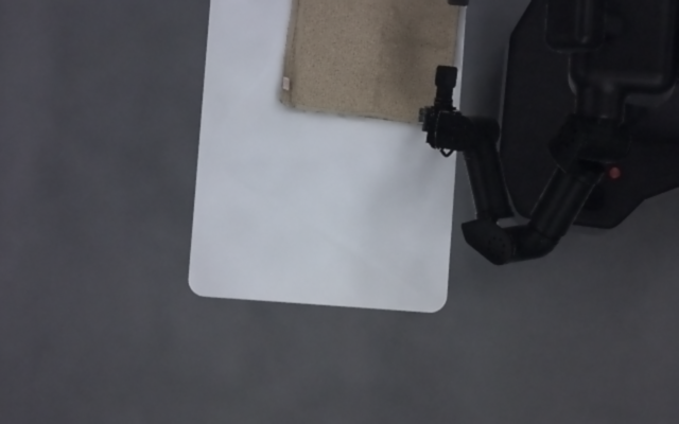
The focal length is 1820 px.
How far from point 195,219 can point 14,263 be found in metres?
0.99

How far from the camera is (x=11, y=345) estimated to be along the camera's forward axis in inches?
197.01

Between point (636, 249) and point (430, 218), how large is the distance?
0.97 m

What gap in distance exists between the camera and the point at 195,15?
16.631 feet

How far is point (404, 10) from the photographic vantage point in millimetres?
4248

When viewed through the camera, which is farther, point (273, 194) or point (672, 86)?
point (273, 194)

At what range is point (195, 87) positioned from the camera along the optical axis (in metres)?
5.05

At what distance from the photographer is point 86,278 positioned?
5.01 metres

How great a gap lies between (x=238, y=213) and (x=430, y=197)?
1.463 feet

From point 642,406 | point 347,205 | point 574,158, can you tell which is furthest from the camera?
point 642,406

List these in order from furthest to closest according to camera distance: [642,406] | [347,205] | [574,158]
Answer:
[642,406], [347,205], [574,158]

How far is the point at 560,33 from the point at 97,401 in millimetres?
1982

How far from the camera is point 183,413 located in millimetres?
4969

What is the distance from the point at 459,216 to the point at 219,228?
0.98 meters

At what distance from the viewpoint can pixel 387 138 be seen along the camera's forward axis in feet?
13.87

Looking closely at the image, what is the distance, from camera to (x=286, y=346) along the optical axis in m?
4.98

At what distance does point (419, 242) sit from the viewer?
13.791ft

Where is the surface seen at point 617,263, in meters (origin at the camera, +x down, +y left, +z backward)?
(0.140, -0.758, -4.963)

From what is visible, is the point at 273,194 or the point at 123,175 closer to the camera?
the point at 273,194

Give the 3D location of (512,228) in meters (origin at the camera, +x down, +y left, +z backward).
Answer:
(0.034, -0.364, -3.823)

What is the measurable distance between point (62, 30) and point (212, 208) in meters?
1.10

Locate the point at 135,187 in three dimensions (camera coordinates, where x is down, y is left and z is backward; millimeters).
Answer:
(-69, 564, -5031)

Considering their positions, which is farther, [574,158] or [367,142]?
[367,142]
